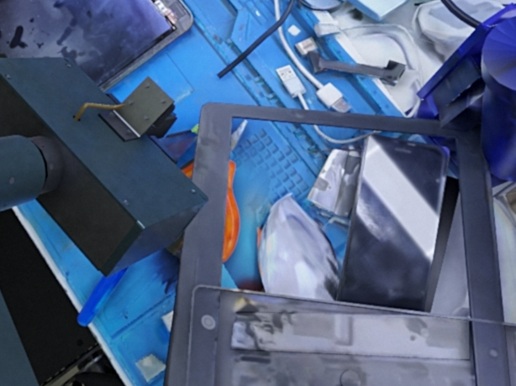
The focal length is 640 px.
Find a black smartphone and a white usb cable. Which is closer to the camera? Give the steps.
Black smartphone: at (386, 277), depth ≈ 49.4 cm
White usb cable: at (329, 94), depth ≈ 55.6 cm
Comparison: 49.4 < 55.6
Closer to the camera: black smartphone
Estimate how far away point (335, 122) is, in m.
0.512
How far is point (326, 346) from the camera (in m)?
0.458
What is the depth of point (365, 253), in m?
0.500
